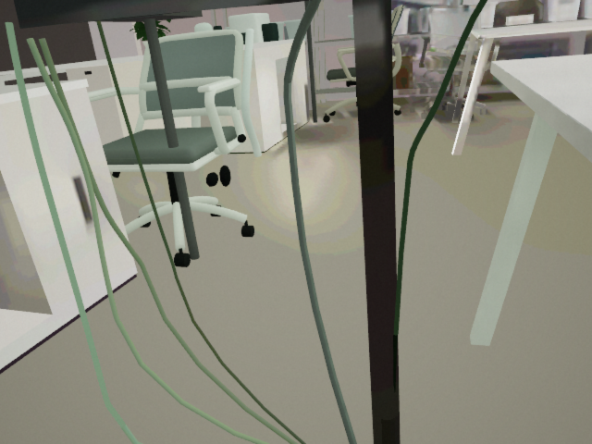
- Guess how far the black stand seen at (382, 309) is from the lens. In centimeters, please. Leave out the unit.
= 55.2
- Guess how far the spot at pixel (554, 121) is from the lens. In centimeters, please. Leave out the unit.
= 53.6
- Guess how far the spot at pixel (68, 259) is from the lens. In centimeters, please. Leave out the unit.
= 40.0
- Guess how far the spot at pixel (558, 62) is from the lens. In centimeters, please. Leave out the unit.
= 93.5
